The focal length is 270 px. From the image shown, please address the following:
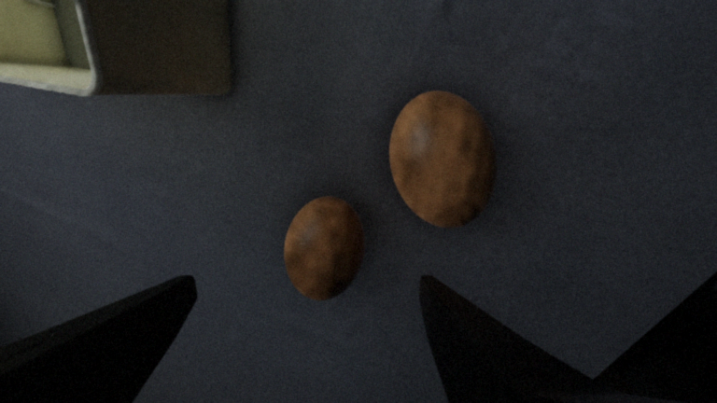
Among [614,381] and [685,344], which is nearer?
[685,344]

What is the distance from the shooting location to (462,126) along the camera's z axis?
9.4 cm

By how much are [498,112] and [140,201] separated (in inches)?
9.39

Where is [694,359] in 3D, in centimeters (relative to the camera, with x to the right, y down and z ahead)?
(34.3, 16.2, 27.1)

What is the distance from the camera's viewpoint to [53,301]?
0.269 metres

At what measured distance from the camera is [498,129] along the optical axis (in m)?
0.127

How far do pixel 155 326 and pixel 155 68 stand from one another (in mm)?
93

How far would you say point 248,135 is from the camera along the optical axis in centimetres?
15.6

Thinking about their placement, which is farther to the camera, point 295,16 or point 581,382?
point 295,16

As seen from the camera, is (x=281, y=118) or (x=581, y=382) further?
(x=281, y=118)

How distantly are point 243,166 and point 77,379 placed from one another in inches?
4.76

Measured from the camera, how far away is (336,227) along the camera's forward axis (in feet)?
0.409

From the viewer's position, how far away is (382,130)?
138 mm

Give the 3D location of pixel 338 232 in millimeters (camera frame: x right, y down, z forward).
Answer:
(-9, 15, 125)

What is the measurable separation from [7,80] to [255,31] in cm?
9.3

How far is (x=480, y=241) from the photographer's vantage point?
0.486ft

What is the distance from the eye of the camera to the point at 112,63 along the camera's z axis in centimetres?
8.7
